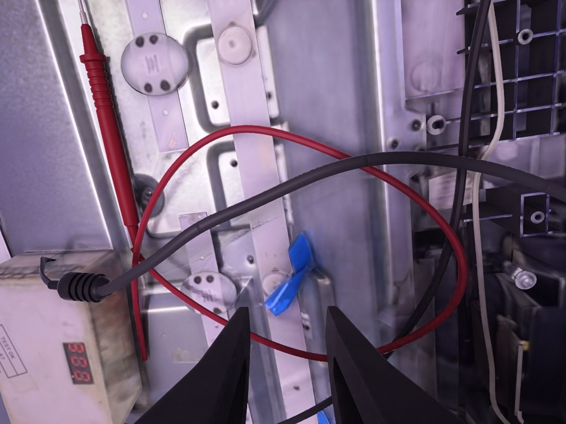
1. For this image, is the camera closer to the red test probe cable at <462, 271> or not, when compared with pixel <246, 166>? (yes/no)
yes
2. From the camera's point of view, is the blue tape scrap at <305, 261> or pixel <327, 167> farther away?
the blue tape scrap at <305, 261>
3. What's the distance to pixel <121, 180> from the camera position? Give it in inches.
5.9 inches
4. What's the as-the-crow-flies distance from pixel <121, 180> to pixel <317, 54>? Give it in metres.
0.102 metres
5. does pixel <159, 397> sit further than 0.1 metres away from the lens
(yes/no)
yes
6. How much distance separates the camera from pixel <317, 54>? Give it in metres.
0.127 metres
